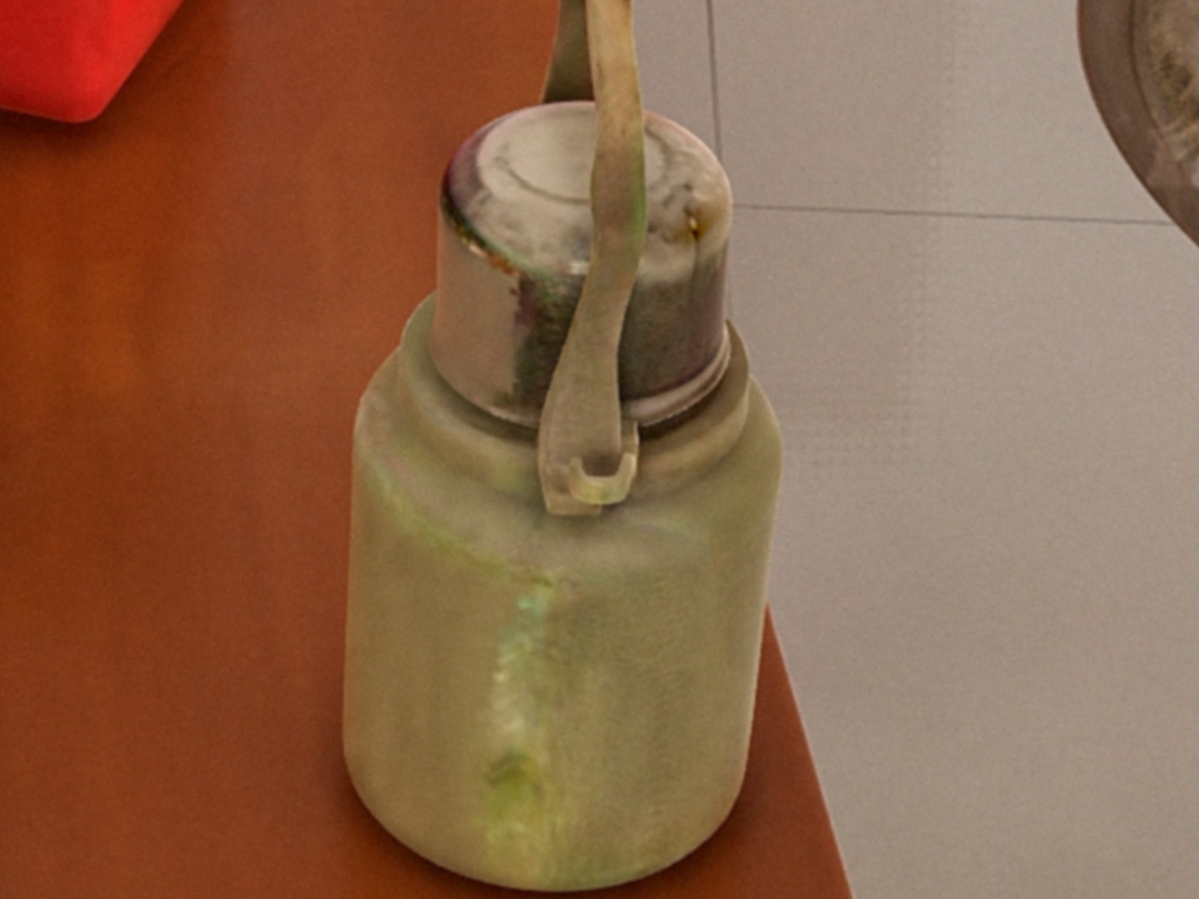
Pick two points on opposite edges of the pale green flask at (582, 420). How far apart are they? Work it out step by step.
Real size ≈ 10.2 cm
Edge pixels: (356, 412), (778, 428)
Size in the image = √((778 - 356)² + (428 - 412)²) = 422 px
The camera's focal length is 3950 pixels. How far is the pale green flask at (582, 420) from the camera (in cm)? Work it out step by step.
Depth = focal length · real size / size in the image = 3950 · 10.2 / 422 = 95.5 cm
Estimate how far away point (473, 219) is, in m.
0.901
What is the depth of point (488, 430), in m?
0.920
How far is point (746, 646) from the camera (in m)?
0.967
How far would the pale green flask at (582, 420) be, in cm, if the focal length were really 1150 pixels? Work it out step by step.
Depth = focal length · real size / size in the image = 1150 · 10.2 / 422 = 27.8 cm
